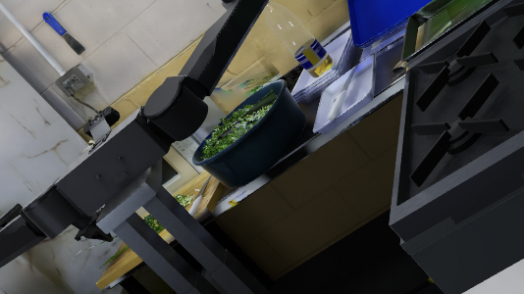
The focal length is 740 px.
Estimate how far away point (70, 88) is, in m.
2.863
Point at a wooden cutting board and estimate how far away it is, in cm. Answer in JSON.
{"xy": [123, 265], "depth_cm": 236.4}
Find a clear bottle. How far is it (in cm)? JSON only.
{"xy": [298, 38], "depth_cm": 251.5}
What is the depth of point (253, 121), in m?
2.282
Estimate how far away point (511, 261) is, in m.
1.391
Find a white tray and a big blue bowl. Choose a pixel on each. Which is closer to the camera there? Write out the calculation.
White tray: pixel (335, 52), depth ≈ 269.3 cm
Big blue bowl: pixel (265, 155), depth ≈ 220.8 cm
Comparison: 220.8 < 269.3
Answer: big blue bowl
